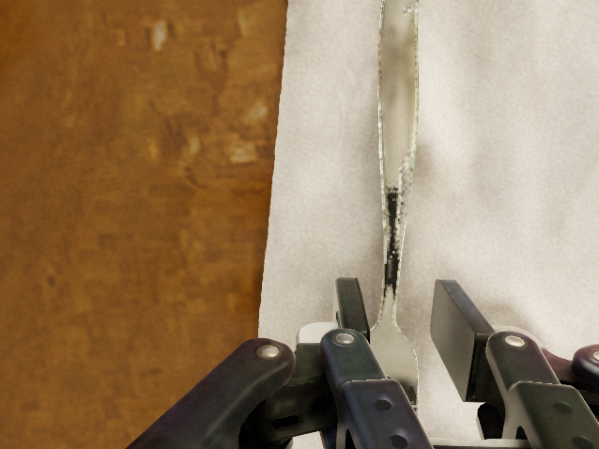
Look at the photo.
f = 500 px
(1) What depth does the camera see the surface at column 127, row 11 at?
Solution: 7 in
(2) How distant is the surface at column 7, row 60 from the silver fork seen at column 395, row 46?
Solution: 5 in
(3) What distance is the surface at column 450, row 68 from the camera at?
Solution: 7 in
(4) How far is the surface at column 450, row 68 located from the surface at column 395, row 95?
Solution: 1 in
(5) Depth estimate for the silver fork seen at column 395, row 46, please.
Solution: 7 in
(6) How much distance separates the camera from the surface at column 140, row 68?
Solution: 7 in
